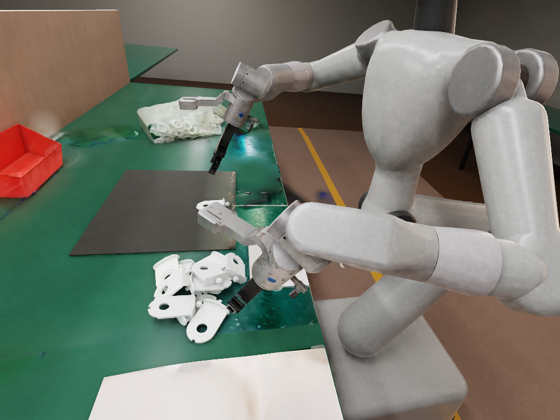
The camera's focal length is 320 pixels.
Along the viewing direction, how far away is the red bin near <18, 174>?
44.2 inches

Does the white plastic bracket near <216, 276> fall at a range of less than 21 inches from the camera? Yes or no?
no

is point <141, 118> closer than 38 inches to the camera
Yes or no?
no

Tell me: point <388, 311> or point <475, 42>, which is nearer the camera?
point <475, 42>

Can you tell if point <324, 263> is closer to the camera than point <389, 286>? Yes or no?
yes

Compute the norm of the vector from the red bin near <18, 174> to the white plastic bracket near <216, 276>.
34.1 inches

